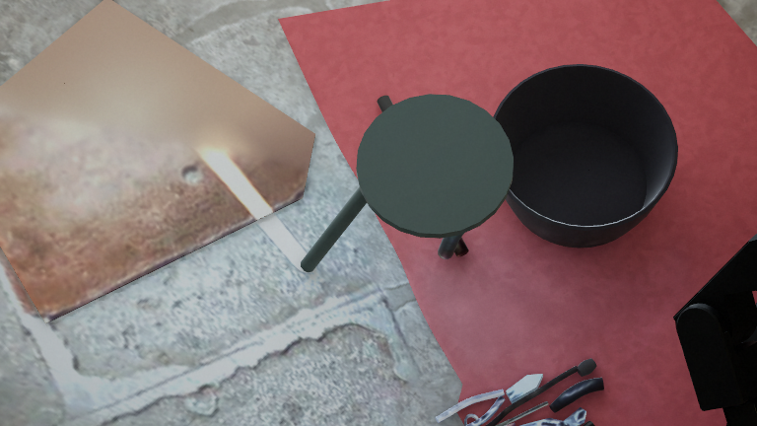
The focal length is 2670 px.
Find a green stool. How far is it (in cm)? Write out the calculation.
Pixel: (405, 180)
Edge pixels: (356, 171), (475, 227)
Size in the image = sqrt((475 - 356)^2 + (227 - 171)^2) = 132 px
True size: about 21.8 cm
Distance from the camera = focal length * true size / size in the image = 2670 * 21.8 / 132 = 441.0 cm
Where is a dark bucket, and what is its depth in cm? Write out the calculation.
Pixel: (581, 167)
Edge pixels: (575, 64), (602, 244)
Size in the image = sqrt((602 - 575)^2 + (244 - 64)^2) = 182 px
True size: about 33.1 cm
Distance from the camera = focal length * true size / size in the image = 2670 * 33.1 / 182 = 485.6 cm
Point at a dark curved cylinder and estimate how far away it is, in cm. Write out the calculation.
Pixel: (583, 388)
Edge pixels: (549, 406), (603, 380)
Size in the image = sqrt((603 - 549)^2 + (406 - 380)^2) = 60 px
True size: about 10.2 cm
Distance from the camera = focal length * true size / size in the image = 2670 * 10.2 / 60 = 453.9 cm
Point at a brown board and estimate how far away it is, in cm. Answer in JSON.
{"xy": [159, 153], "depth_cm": 479.4}
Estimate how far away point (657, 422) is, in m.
4.54
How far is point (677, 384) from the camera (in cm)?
457.1
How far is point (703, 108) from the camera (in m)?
4.81
